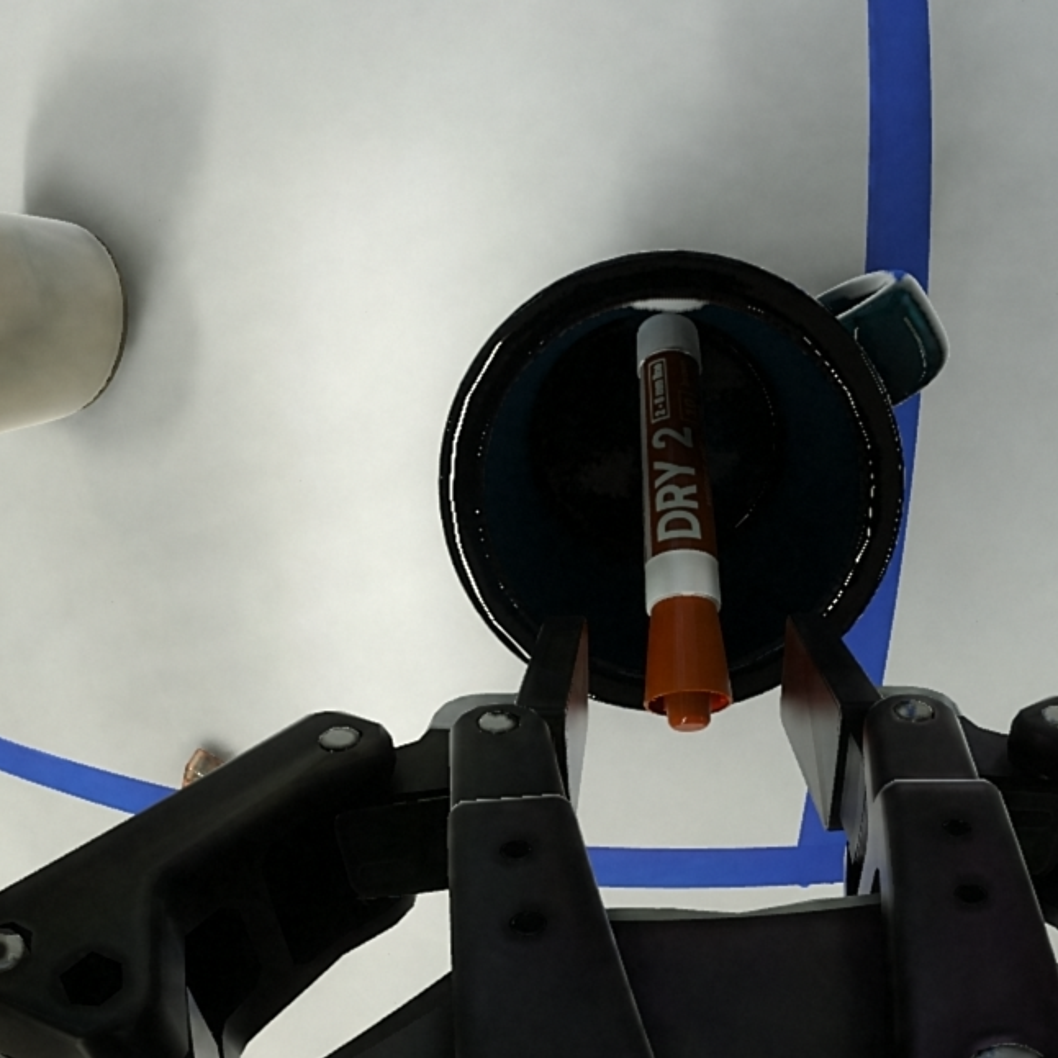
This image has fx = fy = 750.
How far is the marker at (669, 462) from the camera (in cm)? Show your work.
Actual size ≈ 1.7 cm
Opposite edges: (642, 464), (709, 461)
Apparent size = √((709 − 642)² + (464 − 461)²) = 67 px
Depth = focal length × actual size ÷ apparent size = 750 × 1.7 ÷ 67 = 19.0 cm
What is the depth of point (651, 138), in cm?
23.4
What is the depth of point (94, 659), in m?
0.26
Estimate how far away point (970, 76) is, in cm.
23.1
